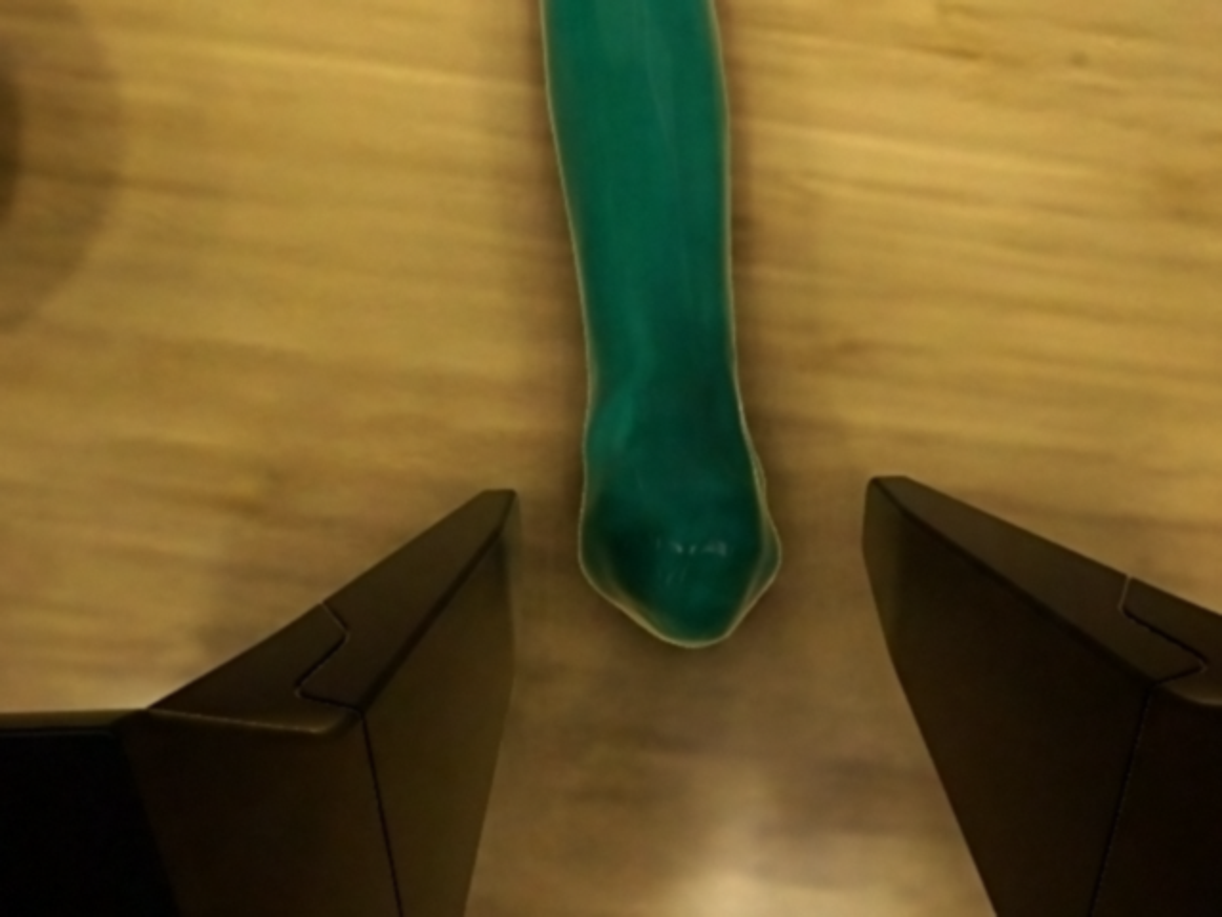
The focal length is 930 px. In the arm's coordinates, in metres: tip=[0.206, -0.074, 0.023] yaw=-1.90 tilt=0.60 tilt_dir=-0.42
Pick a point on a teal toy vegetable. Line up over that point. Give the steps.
Teal toy vegetable: at (613, 119)
Where the gripper would land: (674, 536)
Error right in the image: about -0.009 m
Error up in the image: about 0.053 m
Image right, in the arm's axes = (cos(yaw), sin(yaw)) = (cos(-1.90), sin(-1.90)) = (-0.323, -0.946)
Image up, in the arm's axes = (-sin(yaw), cos(yaw)) = (0.946, -0.323)
Move = error right * image right + error up * image up = -0.009 * (-0.323, -0.946) + 0.053 * (0.946, -0.323) = (0.053, -0.009) m
Target = tip + move = (0.206, -0.074) + (0.053, -0.009) = (0.259, -0.083) m
Distance to move = sqrt(0.053^2 + (-0.009)^2) = 0.054 m
Already lined up (within 0.02 m)? 0.054 >= 0.02, so no
